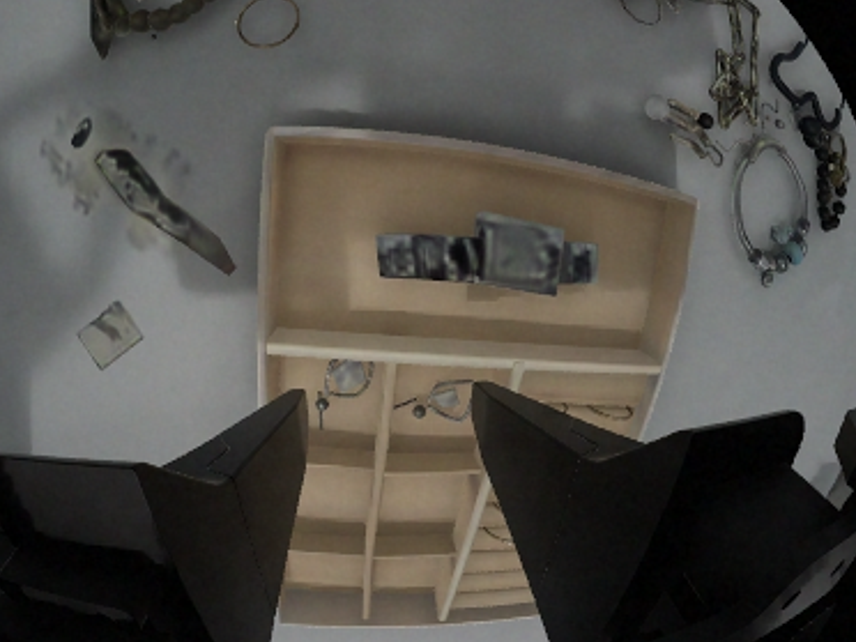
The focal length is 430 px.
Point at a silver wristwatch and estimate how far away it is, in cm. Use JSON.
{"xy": [523, 242], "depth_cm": 13.0}
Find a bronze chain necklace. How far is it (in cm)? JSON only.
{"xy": [744, 100], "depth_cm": 11.6}
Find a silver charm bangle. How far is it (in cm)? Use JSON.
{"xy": [792, 249], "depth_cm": 13.6}
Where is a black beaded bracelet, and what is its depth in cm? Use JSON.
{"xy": [822, 212], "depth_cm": 13.2}
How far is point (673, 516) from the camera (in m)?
0.042
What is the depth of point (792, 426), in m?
0.038
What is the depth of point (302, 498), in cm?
18.2
